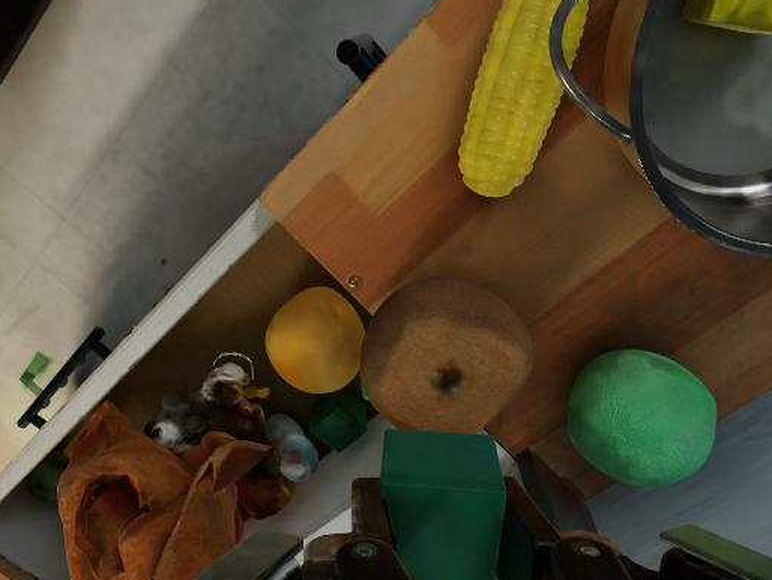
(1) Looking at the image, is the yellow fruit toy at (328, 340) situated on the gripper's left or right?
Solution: left
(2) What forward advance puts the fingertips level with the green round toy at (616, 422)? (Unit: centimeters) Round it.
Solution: roughly 12 centimeters
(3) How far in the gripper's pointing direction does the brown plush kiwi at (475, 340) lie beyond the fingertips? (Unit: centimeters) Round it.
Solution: roughly 11 centimeters
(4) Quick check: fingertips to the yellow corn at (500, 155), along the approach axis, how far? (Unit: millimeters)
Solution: roughly 114 millimeters
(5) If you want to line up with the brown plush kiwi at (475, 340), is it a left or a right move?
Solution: right
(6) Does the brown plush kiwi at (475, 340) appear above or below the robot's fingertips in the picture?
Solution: above
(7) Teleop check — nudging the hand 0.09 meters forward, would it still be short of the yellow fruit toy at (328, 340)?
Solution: yep
